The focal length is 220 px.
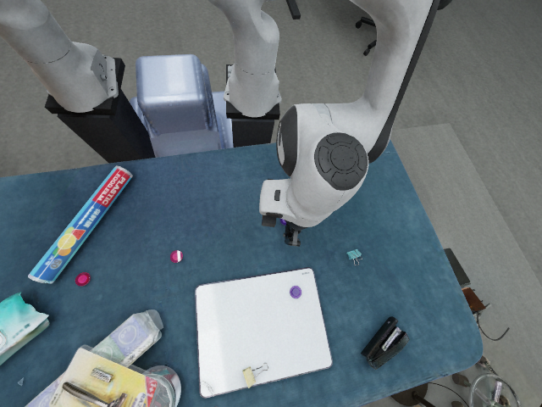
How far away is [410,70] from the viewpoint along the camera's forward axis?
275mm

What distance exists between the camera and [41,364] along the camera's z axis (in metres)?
0.459

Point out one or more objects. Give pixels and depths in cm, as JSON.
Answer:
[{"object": "whiteboard", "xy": [257, 313], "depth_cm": 53.2}, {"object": "black stapler", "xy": [385, 341], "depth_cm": 53.2}]

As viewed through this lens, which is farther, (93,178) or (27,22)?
(93,178)

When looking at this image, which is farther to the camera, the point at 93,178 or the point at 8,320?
the point at 93,178

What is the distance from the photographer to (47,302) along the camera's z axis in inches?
19.49

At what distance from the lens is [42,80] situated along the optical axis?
56.5 cm

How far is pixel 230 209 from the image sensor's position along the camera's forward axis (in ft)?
2.022

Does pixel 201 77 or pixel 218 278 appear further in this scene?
pixel 201 77

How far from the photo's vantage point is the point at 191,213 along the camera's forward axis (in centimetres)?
60.0

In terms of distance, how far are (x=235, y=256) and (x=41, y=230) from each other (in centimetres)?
47.2

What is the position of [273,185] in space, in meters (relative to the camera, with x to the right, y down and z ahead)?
(0.004, -0.033, 0.408)

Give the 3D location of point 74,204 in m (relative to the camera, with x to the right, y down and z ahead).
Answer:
(-0.501, 0.003, 0.571)

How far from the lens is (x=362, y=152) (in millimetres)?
273

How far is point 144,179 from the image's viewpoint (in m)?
0.615

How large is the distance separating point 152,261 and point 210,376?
11.33 inches

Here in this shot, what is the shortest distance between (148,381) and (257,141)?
71.7 cm

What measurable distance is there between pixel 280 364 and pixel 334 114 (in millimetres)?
526
